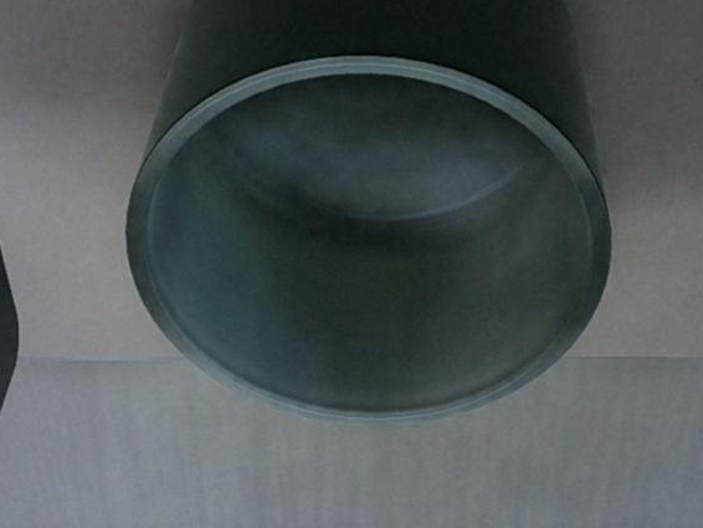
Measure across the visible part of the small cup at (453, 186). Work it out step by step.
True span ~ 5.3 cm
Edges: (161, 95), (611, 236)
Span in pixels = sqrt((611 - 161)**2 + (236 - 95)**2) = 472 px
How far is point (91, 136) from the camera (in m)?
0.198
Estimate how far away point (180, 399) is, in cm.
24.9
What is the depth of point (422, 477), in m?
0.262
